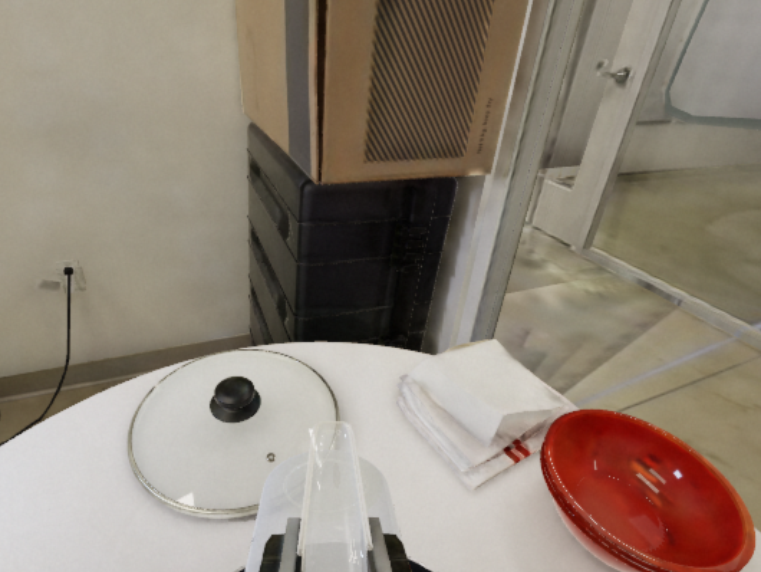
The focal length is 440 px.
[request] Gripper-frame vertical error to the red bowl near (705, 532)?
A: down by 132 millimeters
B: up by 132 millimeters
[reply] A
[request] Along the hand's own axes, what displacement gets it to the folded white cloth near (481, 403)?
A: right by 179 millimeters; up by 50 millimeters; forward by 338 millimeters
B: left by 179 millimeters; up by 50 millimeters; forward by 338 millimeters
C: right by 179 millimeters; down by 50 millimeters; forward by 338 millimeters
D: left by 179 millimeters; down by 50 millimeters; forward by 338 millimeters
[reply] C
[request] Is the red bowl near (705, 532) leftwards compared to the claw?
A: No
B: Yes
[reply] A
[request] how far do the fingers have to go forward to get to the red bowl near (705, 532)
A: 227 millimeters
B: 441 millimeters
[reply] A
